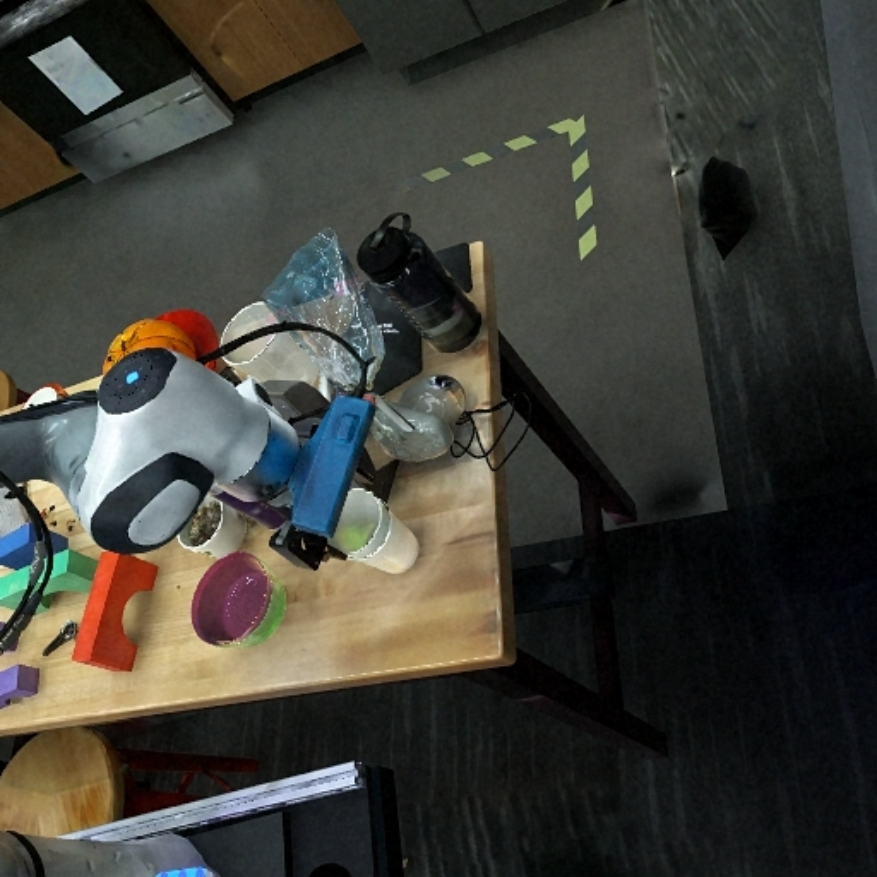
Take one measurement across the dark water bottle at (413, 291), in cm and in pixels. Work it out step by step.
True size ≈ 7.7 cm
Opposite edges: (394, 306), (445, 269)
Size in the image = √((445 - 394)² + (306 - 269)²) = 63 px
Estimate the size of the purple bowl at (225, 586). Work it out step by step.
True size ≈ 11.4 cm
Opposite edges: (196, 633), (263, 567)
Size in the image = √((263 - 196)² + (633 - 567)²) = 94 px
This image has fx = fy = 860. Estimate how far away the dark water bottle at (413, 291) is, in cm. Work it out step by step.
Distance = focal length · true size / size in the image = 860 · 7.7 / 63 = 105.1 cm
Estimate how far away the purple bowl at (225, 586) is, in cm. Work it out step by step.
Distance = focal length · true size / size in the image = 860 · 11.4 / 94 = 104.3 cm
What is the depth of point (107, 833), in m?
1.10
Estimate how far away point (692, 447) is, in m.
2.02
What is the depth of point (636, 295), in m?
2.28
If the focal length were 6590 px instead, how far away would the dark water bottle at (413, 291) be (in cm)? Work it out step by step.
Distance = focal length · true size / size in the image = 6590 · 7.7 / 63 = 805.4 cm
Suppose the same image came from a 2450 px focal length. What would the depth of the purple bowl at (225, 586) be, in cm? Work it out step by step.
Distance = focal length · true size / size in the image = 2450 · 11.4 / 94 = 297.1 cm
